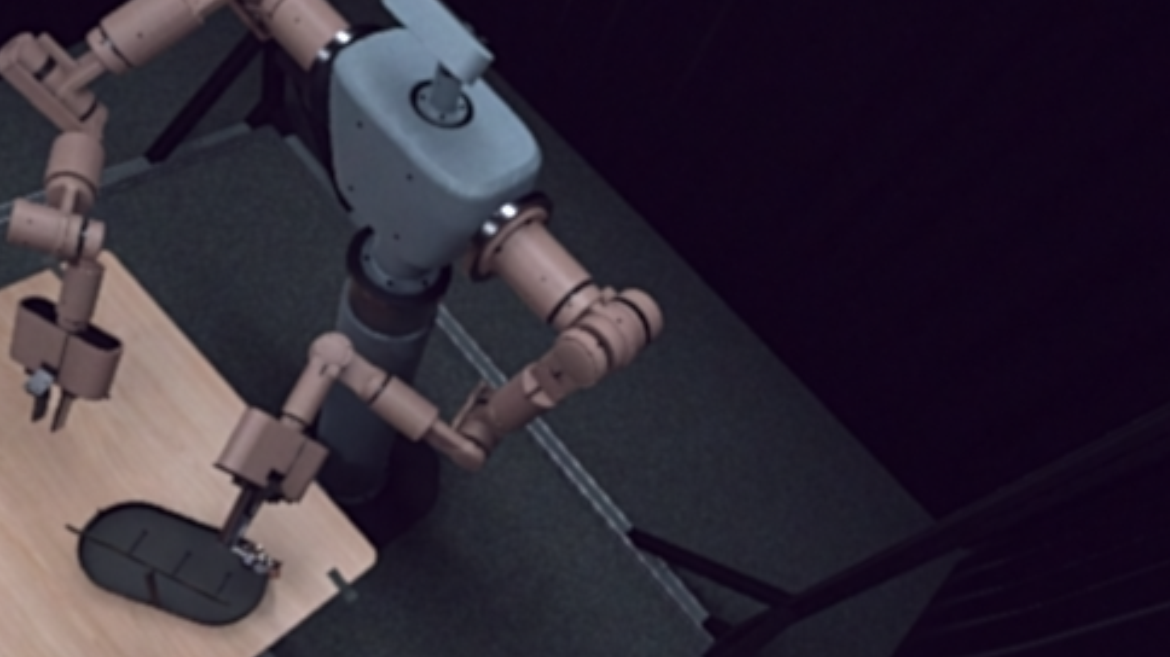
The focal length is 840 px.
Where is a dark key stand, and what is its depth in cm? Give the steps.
Position in the image: (158, 537)
Edge pixels: (148, 606), (182, 514)
Size in the image = sqrt((182 - 148)**2 + (606 - 514)**2) = 98 px
Real size ~ 16.4 cm
Depth = focal length * real size / size in the image = 840 * 16.4 / 98 = 140.6 cm
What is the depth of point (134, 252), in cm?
231.6
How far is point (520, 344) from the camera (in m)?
2.632
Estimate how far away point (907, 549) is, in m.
1.670
